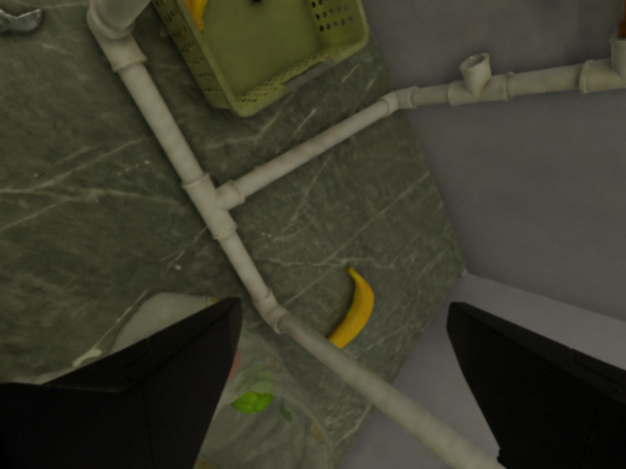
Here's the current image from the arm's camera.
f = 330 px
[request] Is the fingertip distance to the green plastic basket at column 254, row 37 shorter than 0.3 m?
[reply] No.
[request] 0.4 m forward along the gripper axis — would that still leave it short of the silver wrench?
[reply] No.
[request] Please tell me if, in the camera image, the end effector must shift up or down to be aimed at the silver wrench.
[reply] In image space, the end effector points at the silver wrench after moving up.
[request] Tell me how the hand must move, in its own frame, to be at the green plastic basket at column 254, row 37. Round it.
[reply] The hand-frame displacement from the fingertips to the green plastic basket at column 254, row 37 is 0.09 m left, 0.17 m up and 0.35 m forward.
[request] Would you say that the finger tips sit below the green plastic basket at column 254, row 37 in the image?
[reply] Yes.
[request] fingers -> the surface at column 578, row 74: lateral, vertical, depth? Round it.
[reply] To bring the fingertips to the surface at column 578, row 74, the gripper must move 0.27 m right, 0.12 m up and 0.30 m forward.
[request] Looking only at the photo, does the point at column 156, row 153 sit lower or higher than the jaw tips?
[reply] The point at column 156, row 153 is higher in the photo.
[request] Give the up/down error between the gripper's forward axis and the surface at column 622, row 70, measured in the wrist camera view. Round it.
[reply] From the hand camera's perspective, the surface at column 622, row 70 is offset from the gripper centerline by 0.12 m up.
